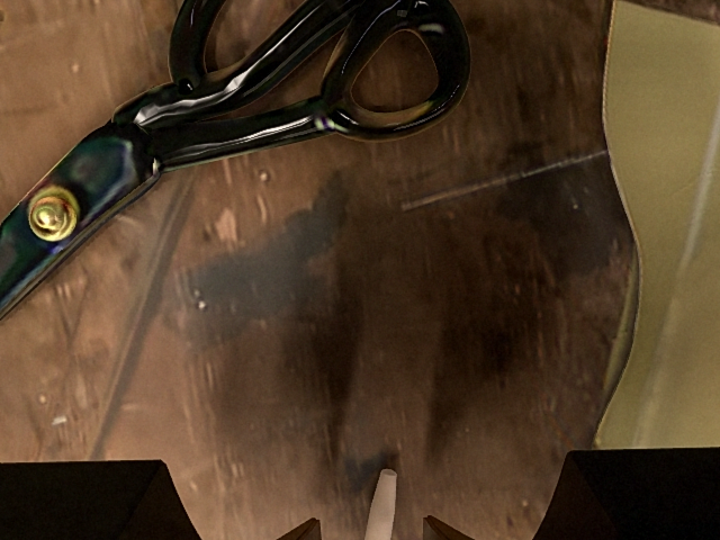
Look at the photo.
Horizontal alignment with point (426, 17) requires moving which way, left or right?

Right.

How much up-down offset separates point (714, 354) from the TCP's approach line in the tool frame? A rough figure will do. Say it as you would aloud.

Four centimetres up.

Alignment to point (626, 444), two components please: lateral and vertical. A rough figure will do. Say it as you would aloud.

Eight centimetres right, then one centimetre up.

Would a 5 centimetres advance of the TCP along its approach vector fall short of point (714, 354)?

No.

